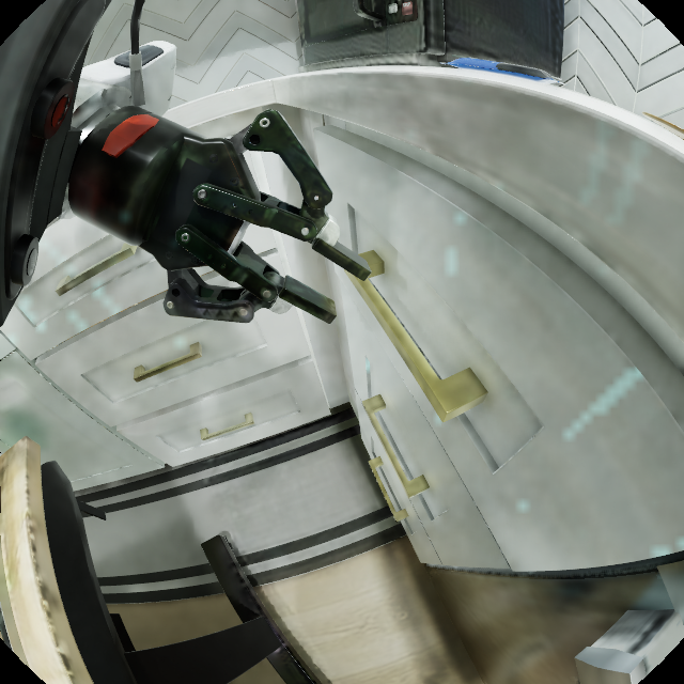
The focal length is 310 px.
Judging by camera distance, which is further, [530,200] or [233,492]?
[233,492]

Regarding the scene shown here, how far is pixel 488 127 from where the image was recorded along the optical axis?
0.063m

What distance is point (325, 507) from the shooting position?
2.636 ft

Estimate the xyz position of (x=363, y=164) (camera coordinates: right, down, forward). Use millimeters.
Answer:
(15, -118, 184)

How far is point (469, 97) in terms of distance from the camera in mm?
63

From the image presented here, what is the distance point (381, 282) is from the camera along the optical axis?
0.258 m

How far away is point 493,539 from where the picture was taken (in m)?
0.187

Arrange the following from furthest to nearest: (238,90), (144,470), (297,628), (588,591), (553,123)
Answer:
(144,470), (297,628), (238,90), (588,591), (553,123)

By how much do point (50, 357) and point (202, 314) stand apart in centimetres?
49.9

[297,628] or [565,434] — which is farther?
[297,628]

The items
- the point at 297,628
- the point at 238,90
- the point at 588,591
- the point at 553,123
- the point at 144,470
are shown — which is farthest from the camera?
the point at 144,470

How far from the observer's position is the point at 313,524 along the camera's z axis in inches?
30.44

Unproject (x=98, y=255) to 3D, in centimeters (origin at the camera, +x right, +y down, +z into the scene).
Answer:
(-34.5, -12.2, 33.6)

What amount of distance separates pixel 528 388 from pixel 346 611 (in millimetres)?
853

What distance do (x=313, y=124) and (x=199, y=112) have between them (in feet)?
0.437

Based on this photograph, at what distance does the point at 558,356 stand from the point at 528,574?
18.0cm

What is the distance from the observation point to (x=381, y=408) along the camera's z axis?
1.380 feet

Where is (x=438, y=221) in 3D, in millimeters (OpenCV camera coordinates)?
(46, -57, 134)

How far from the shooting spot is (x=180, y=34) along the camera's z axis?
0.468 meters

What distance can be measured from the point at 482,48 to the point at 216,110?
40.7 centimetres

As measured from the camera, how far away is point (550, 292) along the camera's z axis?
86 mm

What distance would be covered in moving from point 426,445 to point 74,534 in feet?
1.392
